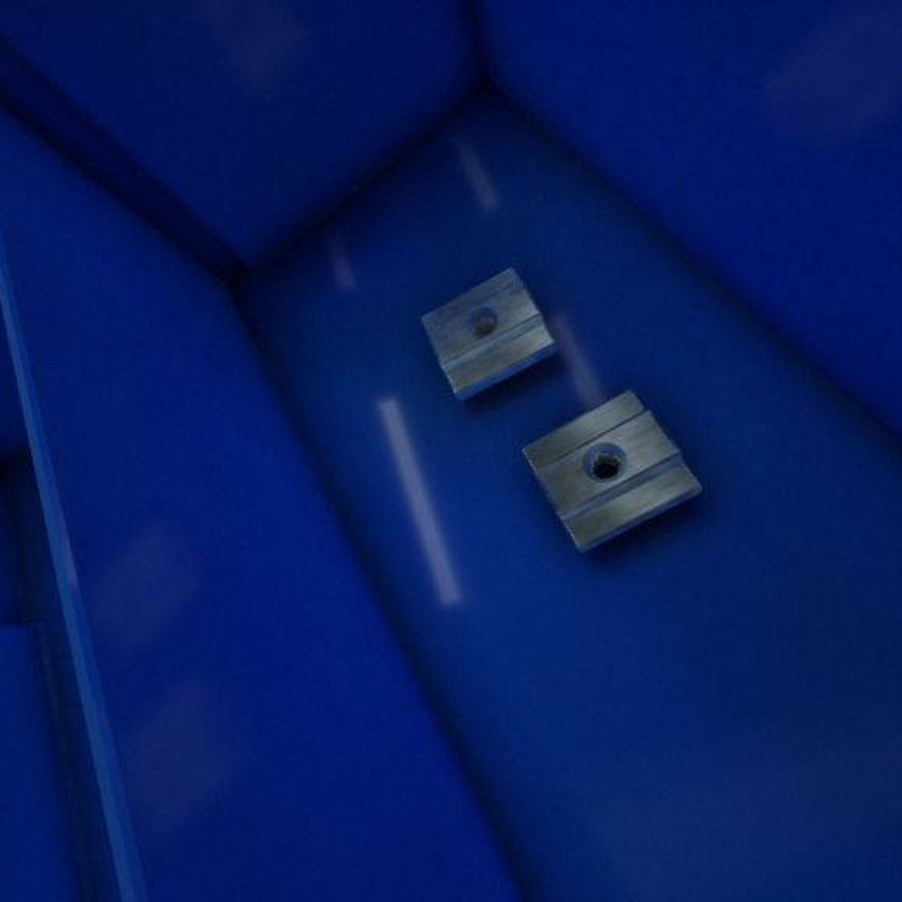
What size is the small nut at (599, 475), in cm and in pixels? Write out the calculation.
True size ≈ 1.9 cm
Opposite edges: (551, 503), (670, 436)
Size in pixels = √((670 - 551)² + (503 - 436)²) = 137 px
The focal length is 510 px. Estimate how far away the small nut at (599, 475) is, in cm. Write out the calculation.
Distance = focal length × true size / size in pixels = 510 × 1.9 / 137 = 7.1 cm
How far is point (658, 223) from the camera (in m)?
0.09
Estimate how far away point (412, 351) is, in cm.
10.4
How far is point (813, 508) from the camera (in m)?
0.07
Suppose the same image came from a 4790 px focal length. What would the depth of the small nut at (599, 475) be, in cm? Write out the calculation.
Distance = focal length × true size / size in pixels = 4790 × 1.9 / 137 = 66.4 cm
